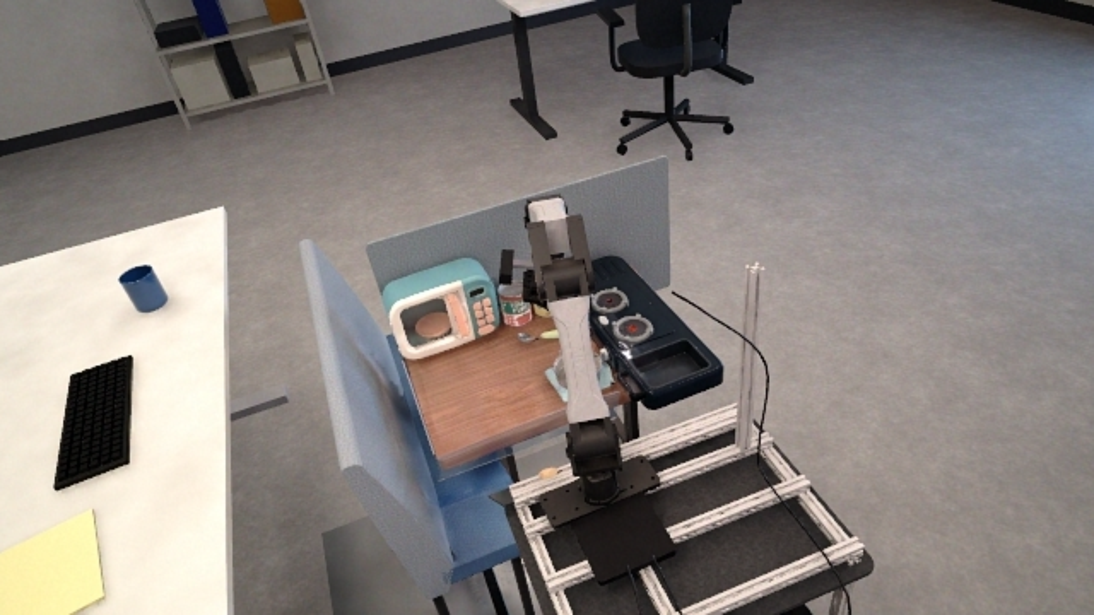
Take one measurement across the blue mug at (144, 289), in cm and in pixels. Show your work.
Actual span ≈ 12.5 cm
Opposite edges: (131, 268), (157, 310)
Span in pixels = √((157 - 131)² + (310 - 268)²) = 49 px
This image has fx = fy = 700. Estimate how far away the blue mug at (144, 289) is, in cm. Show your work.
Depth = focal length × actual span / span in pixels = 700 × 12.5 / 49 = 178.6 cm
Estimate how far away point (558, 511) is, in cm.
115.9
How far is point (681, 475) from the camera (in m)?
1.205
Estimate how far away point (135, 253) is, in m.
2.018
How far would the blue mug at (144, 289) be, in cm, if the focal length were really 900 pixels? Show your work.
Depth = focal length × actual span / span in pixels = 900 × 12.5 / 49 = 229.6 cm
